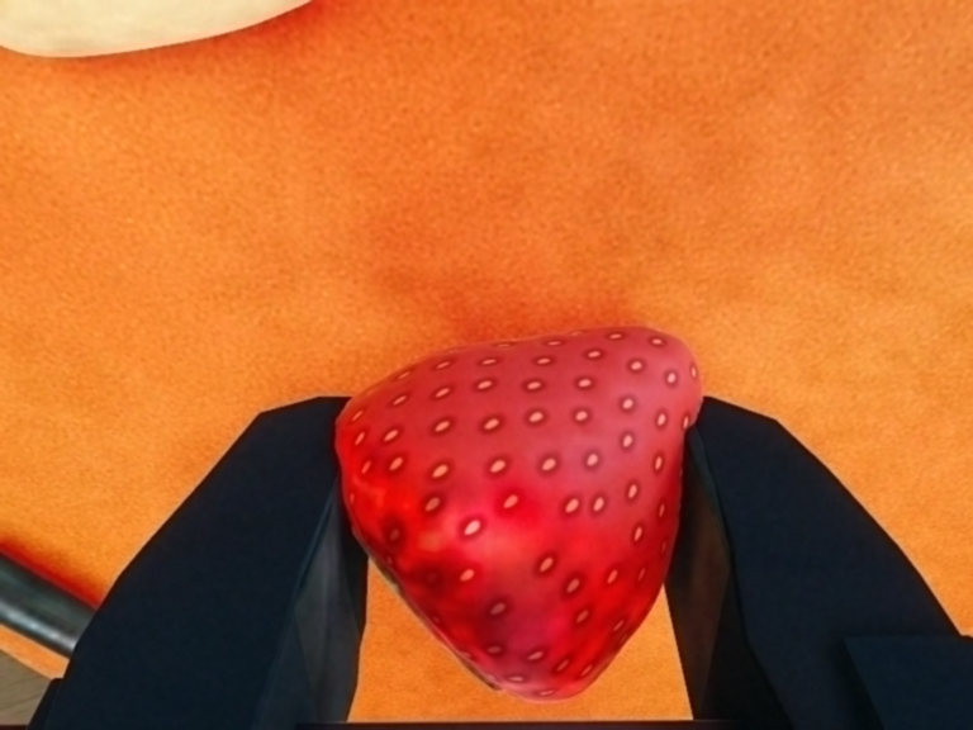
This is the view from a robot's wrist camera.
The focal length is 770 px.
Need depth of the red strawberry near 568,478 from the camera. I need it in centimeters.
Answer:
7.2 centimeters, roughly.
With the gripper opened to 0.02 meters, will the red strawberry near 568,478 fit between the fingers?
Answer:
no
